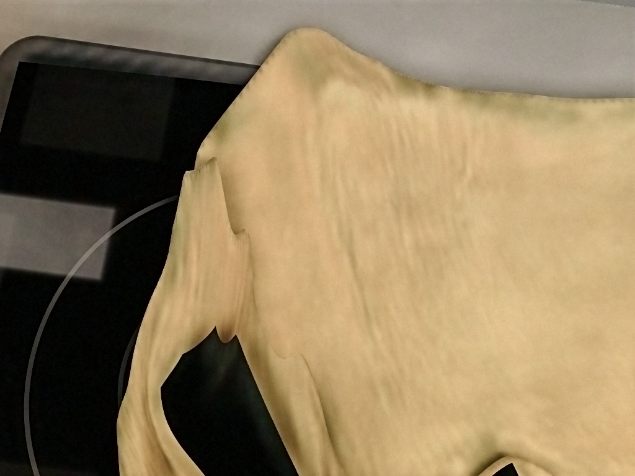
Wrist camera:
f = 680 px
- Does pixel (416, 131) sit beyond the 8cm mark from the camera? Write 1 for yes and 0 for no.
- 1
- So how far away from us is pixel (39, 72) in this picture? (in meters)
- 0.194m
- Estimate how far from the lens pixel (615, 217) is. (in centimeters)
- 18.1cm
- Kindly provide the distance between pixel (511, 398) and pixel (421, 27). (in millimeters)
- 111mm
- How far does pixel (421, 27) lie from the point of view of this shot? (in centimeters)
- 20.6cm
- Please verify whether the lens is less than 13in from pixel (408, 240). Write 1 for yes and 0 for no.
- 1
